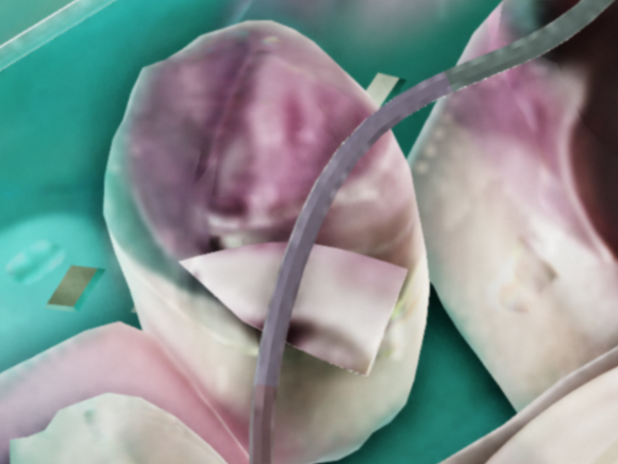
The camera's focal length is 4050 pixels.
Estimate the distance from the camera to the thin cord at [328, 182]. Answer: The thin cord at [328, 182] lies at roughly 440 mm from the camera.
I want to know how far the surface at [318, 10] is from the camera. Answer: In camera coordinates, the surface at [318, 10] has a depth of 484 mm.
Would you say the surface at [558, 296] sits under 200 mm away from the camera? Write 1 for yes and 0 for no. Answer: 0
The surface at [367, 394] — depth? Answer: The z-distance from the camera to the surface at [367, 394] is 477 mm.
How far does the thin cord at [328, 182] sit from the surface at [558, 296]? Answer: The distance from the surface at [558, 296] to the thin cord at [328, 182] is 43 mm.
What is the depth value of the surface at [315, 201]? Answer: The z-distance from the camera to the surface at [315, 201] is 440 mm.
Where along the depth axis is the surface at [457, 363], counting from the camera? Answer: The depth of the surface at [457, 363] is 506 mm.
